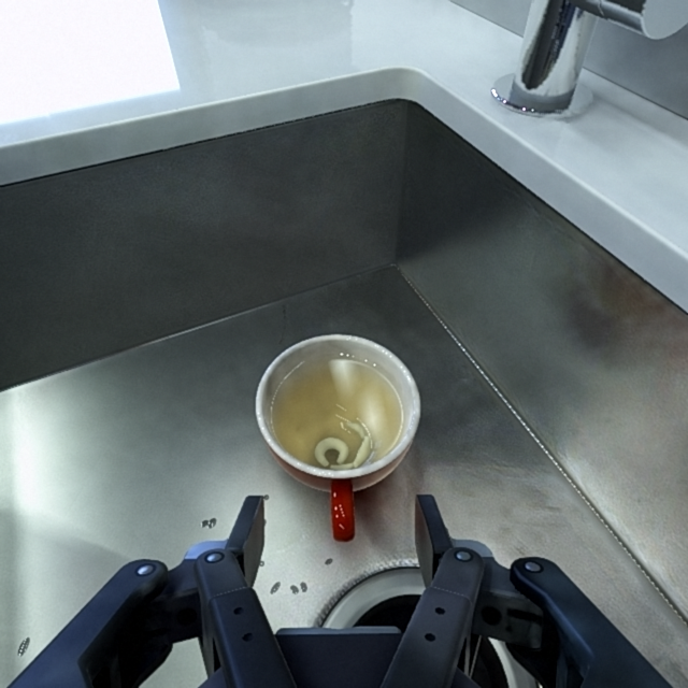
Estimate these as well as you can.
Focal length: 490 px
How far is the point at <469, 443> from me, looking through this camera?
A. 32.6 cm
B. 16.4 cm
A
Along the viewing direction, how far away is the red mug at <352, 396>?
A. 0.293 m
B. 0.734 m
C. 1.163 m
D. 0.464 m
A
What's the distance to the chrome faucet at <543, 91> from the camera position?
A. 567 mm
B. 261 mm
B
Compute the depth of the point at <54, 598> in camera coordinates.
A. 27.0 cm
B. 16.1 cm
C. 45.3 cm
A
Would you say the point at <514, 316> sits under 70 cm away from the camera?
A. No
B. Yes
B
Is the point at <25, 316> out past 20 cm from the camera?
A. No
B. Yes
B
